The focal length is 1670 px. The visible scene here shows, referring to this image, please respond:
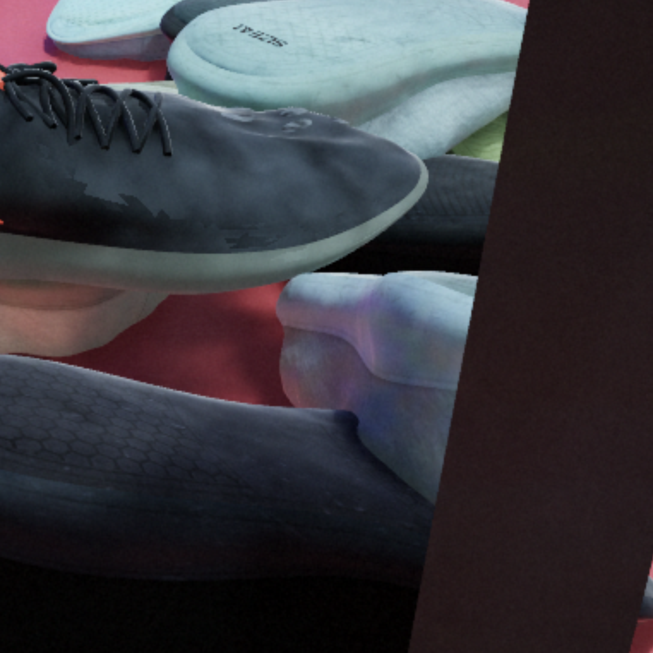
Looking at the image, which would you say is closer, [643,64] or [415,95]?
[643,64]

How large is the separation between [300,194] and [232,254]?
0.037 m

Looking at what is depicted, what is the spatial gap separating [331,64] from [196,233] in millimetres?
140

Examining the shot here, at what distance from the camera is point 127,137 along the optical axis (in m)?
0.614

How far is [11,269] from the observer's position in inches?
23.91

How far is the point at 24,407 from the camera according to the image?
1.378 ft

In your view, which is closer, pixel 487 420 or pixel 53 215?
pixel 487 420

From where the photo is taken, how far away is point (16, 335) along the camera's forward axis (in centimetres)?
64.6

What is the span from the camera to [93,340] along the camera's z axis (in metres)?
0.658

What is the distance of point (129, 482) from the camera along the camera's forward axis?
403 millimetres

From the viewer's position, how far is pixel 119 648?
16.40 inches

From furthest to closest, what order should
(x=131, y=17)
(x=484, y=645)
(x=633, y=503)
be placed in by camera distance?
(x=131, y=17) > (x=484, y=645) > (x=633, y=503)

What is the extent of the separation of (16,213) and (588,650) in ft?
1.075

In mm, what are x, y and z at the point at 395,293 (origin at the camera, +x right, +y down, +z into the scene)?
(20, -9, 479)

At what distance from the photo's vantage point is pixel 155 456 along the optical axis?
419 mm

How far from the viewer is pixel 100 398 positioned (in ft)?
1.455

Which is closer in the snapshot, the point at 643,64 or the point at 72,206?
the point at 643,64

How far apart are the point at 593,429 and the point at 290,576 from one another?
153mm

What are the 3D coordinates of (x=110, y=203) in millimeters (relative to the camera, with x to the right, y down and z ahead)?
(-77, -44, 598)

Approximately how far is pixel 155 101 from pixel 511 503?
350 mm

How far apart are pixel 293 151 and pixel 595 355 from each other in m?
0.352

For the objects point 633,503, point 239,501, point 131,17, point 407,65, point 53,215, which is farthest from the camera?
point 131,17

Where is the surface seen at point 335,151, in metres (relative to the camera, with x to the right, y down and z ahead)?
(0.003, -0.067, 0.644)
